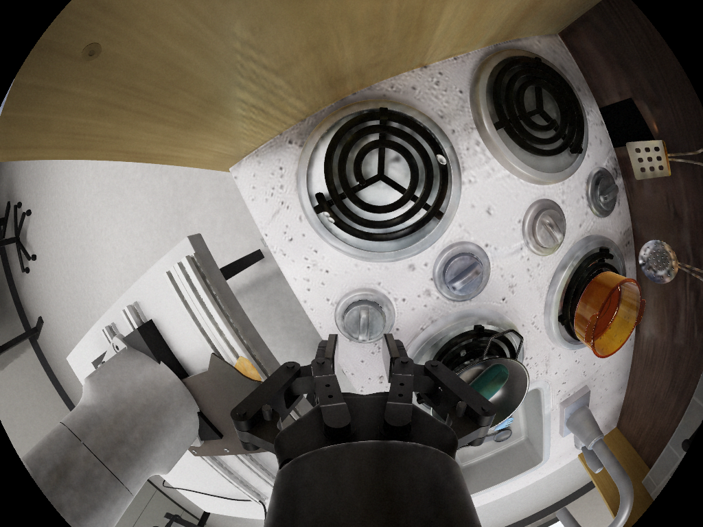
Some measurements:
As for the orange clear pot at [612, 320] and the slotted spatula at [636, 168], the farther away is the orange clear pot.
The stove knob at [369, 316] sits 0.218 m from the camera.
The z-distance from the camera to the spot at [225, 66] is 0.087 m.
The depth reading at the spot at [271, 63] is 0.103 m.
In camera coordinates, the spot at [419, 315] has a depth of 0.232 m.
